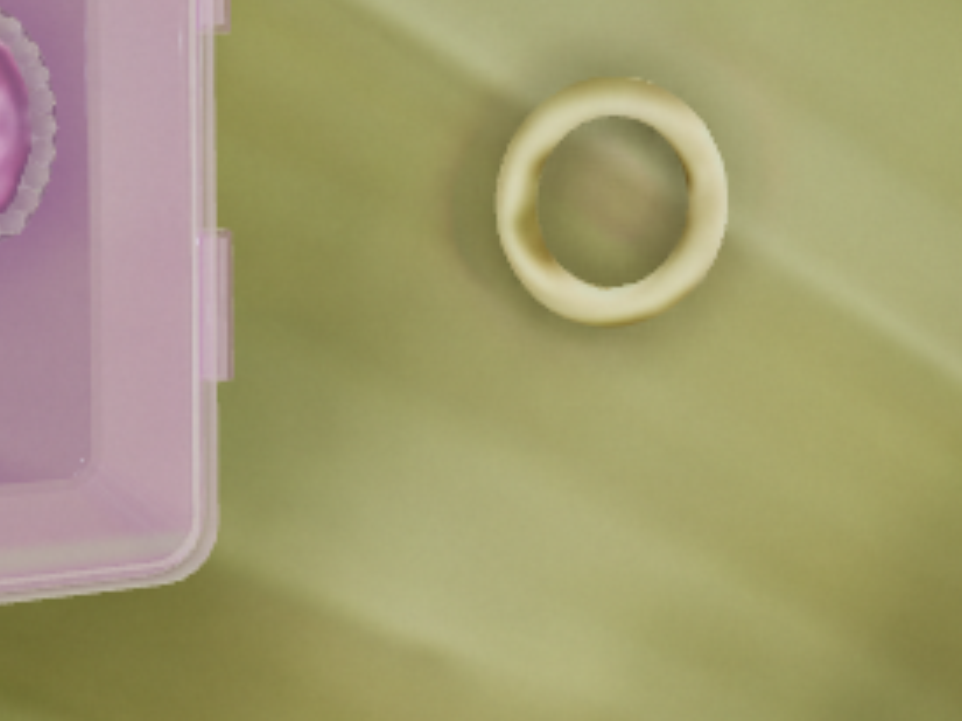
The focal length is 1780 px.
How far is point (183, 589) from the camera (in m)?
0.251
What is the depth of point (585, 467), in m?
0.280
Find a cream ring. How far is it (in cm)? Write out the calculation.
Pixel: (547, 274)
Endpoints: (612, 77), (612, 328)
Apparent size = 328 − 77 = 251 px
True size ≈ 3.9 cm
Depth = focal length × true size ÷ apparent size = 1780 × 3.9 ÷ 251 = 27.7 cm
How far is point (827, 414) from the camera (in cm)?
30.2
